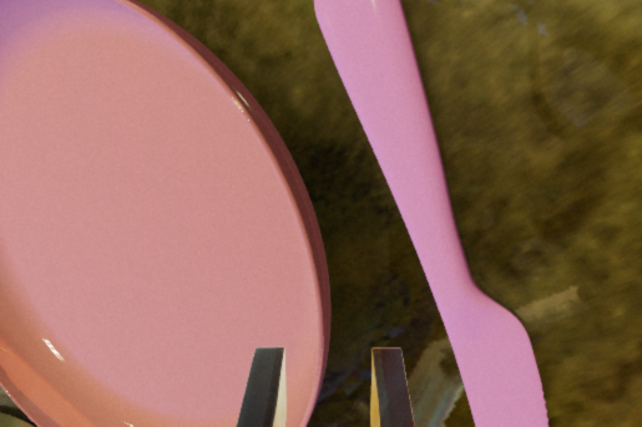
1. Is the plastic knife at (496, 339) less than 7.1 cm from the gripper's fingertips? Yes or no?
yes
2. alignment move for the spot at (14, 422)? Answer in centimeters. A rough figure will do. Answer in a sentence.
Slide 15 cm left and 11 cm down.
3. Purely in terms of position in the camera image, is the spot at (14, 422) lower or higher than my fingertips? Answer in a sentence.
In the camera image, the spot at (14, 422) appears lower than the fingertips.
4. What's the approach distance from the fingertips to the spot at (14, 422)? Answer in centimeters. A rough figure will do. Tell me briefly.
10 cm in the pointing direction.
